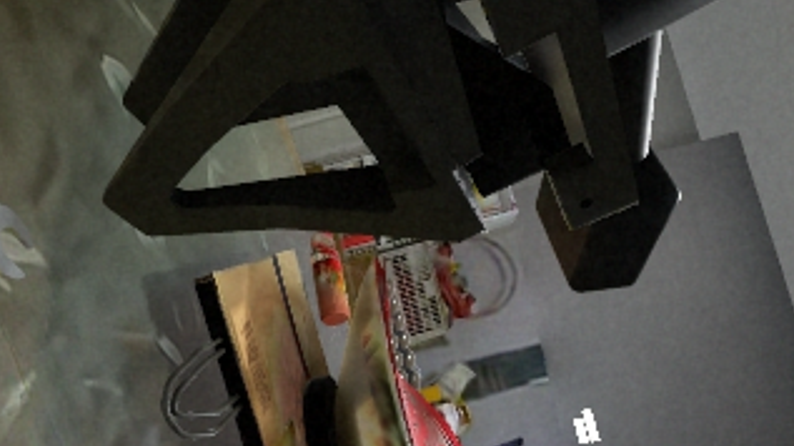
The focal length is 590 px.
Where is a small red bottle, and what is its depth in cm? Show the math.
Pixel: (339, 304)
Edge pixels: (323, 246), (336, 325)
Span in the image = sqrt((336 - 323)^2 + (325 - 246)^2) = 80 px
Physical span ≈ 10.4 cm
Depth = focal length * physical span / span in the image = 590 * 10.4 / 80 = 76.7 cm
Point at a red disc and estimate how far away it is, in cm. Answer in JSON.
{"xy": [444, 444], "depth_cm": 62.4}
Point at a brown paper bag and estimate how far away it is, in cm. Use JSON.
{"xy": [234, 304], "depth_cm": 37.4}
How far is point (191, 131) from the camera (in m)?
0.11
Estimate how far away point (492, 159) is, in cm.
12.2
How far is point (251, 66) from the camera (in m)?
0.09
